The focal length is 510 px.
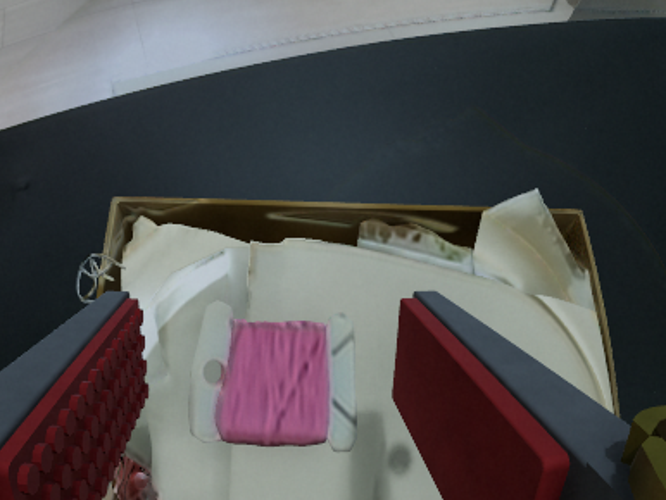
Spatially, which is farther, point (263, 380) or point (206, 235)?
point (206, 235)

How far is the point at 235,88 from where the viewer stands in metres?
0.231

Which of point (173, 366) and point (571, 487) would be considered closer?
point (571, 487)

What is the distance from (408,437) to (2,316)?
16.0 centimetres

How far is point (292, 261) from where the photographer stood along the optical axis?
0.137 meters

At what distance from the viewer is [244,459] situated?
4.61 inches

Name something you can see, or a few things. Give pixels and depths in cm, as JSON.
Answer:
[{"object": "pink floss card", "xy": [304, 385], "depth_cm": 12.4}]

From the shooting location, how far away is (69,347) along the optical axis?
6.2 cm

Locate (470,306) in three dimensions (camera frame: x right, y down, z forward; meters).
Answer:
(0.039, 0.016, 0.143)

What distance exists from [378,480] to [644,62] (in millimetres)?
316

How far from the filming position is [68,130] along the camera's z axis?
211 millimetres

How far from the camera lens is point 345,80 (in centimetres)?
24.1

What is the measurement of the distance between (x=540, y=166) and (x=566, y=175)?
0.049 ft

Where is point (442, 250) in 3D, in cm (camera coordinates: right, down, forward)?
(3.4, 0.0, 15.9)

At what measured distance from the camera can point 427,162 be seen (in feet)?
0.747

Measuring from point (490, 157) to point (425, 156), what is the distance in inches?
1.32

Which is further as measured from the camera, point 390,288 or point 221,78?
point 221,78

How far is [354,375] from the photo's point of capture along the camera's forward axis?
129 mm
